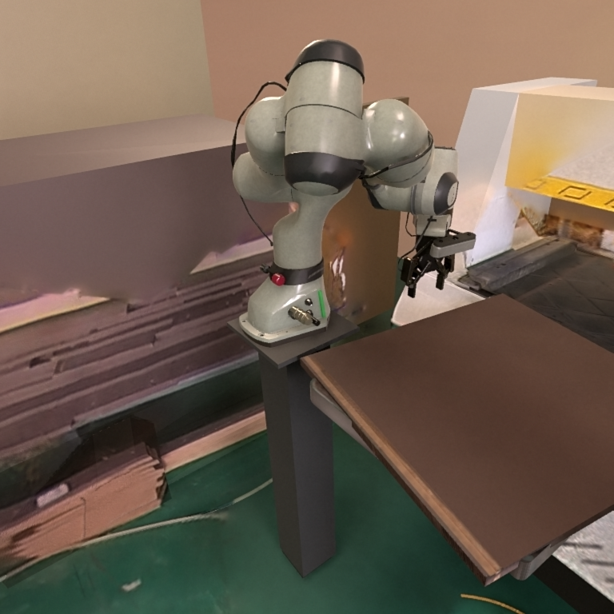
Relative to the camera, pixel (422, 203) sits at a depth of 103.0 centimetres.
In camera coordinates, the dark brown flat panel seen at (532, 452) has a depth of 82.7 centimetres.
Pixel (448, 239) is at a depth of 111.4 centimetres.
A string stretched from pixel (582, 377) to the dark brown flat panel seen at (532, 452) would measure 25.5 centimetres.
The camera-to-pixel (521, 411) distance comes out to 91.2 centimetres.
